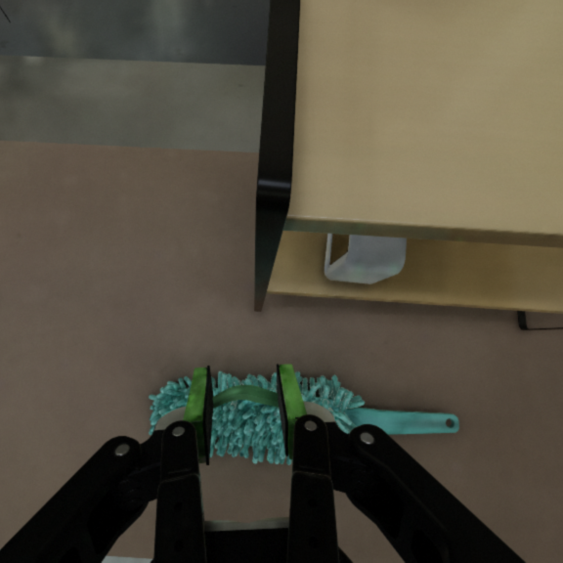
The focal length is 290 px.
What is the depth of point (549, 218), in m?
0.109
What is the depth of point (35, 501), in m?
0.395
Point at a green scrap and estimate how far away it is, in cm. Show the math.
Location: (221, 398)
Opposite edges: (213, 397), (277, 396)
Apparent size = √((277 - 213)² + (397 - 396)²) = 64 px
Actual size ≈ 3.3 cm
Distance = focal length · actual size / apparent size = 290 · 3.3 / 64 = 15.0 cm
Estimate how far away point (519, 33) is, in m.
0.125
